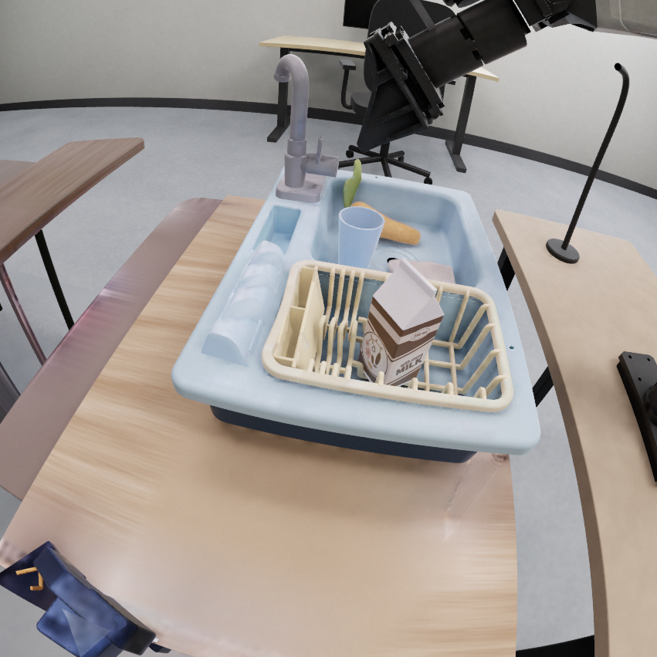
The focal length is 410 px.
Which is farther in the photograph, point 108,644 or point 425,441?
point 425,441

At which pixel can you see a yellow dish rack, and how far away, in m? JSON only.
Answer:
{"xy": [282, 352], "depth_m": 0.310}

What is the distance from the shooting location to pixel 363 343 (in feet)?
1.086

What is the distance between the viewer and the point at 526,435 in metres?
0.259

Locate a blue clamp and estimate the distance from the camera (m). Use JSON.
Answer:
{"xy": [85, 628], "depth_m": 0.146}

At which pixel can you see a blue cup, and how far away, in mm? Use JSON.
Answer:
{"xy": [353, 246], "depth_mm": 410}

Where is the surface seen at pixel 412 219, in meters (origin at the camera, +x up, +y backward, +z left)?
(0.148, -0.543, -0.119)

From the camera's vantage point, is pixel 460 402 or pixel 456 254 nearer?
pixel 460 402

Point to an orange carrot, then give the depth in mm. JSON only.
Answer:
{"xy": [403, 235], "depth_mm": 499}

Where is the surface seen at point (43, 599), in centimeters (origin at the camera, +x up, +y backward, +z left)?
(-19.8, -18.9, 18.3)

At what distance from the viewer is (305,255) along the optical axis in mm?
378

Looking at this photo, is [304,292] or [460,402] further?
[304,292]

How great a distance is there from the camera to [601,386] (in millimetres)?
447

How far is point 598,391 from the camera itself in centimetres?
44.1

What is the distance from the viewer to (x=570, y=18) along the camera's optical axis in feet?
0.761

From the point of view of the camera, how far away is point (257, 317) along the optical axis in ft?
0.988

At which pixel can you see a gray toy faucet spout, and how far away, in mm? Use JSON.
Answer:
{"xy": [298, 68], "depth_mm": 363}

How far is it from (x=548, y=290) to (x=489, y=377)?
35.0 cm

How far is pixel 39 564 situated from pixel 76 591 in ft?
0.138

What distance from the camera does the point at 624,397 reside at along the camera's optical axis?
43.5 cm

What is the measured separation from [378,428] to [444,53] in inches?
12.39

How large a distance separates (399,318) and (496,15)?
0.916 ft
